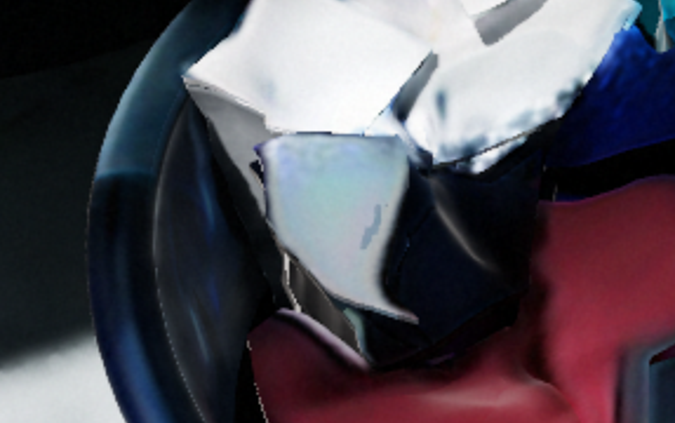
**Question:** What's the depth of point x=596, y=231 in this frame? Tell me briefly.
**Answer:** Its depth is about 33.0 cm.

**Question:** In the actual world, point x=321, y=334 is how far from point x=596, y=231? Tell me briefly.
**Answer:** They're about 7.1 cm apart.

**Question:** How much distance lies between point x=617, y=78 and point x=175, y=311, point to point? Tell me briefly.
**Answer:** Estimated: 11.9 cm.

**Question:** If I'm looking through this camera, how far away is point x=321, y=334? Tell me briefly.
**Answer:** Maybe 31.1 cm.

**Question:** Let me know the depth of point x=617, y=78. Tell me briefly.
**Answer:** I'd estimate 33.8 cm.

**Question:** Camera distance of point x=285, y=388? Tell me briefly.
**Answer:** Estimated at 30.2 cm.

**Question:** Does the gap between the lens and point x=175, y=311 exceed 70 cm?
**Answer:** No

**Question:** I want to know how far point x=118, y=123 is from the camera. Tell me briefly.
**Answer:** Looks like 31.6 cm.

